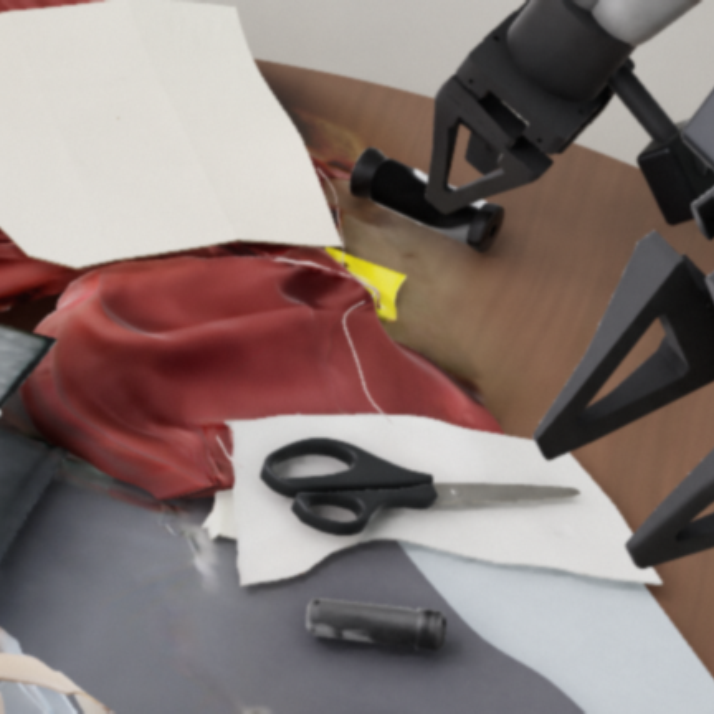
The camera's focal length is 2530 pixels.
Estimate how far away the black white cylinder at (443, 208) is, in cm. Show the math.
Real size ≈ 8.6 cm
Edges: (353, 167), (499, 234)
Size in pixels = sqrt((499 - 353)^2 + (234 - 167)^2) = 161 px
Depth = focal length * real size / size in pixels = 2530 * 8.6 / 161 = 135.1 cm
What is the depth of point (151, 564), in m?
1.111
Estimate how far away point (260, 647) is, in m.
1.087
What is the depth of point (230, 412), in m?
1.183
